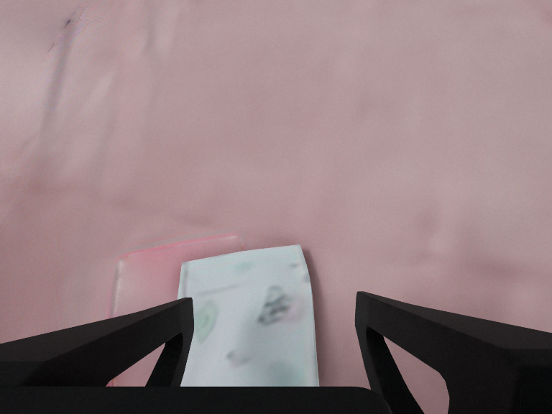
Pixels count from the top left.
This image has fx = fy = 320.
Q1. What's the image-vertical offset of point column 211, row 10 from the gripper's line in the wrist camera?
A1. 163 mm up

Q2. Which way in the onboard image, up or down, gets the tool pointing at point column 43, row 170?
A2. up

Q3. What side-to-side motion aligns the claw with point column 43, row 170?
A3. 150 mm to the left

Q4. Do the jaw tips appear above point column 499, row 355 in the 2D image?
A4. yes

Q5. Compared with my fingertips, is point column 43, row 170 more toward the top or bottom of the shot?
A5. top

